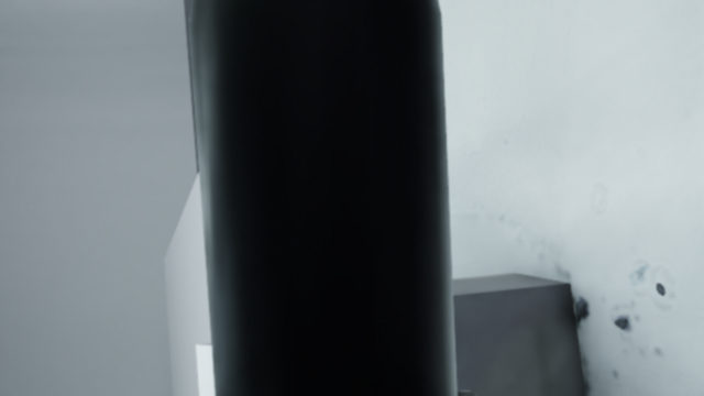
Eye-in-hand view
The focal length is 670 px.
What's the depth to the spot at pixel column 316, row 169? Measure in centimeters.
Answer:
7.7 cm
Which is closer to where the photo was taken from, the spot at pixel column 617, row 261 or the spot at pixel column 518, row 230?
Answer:
the spot at pixel column 617, row 261
Work out which of the spot at pixel column 658, row 130 and the spot at pixel column 341, row 386 is closer to the camera.
Answer:
the spot at pixel column 341, row 386
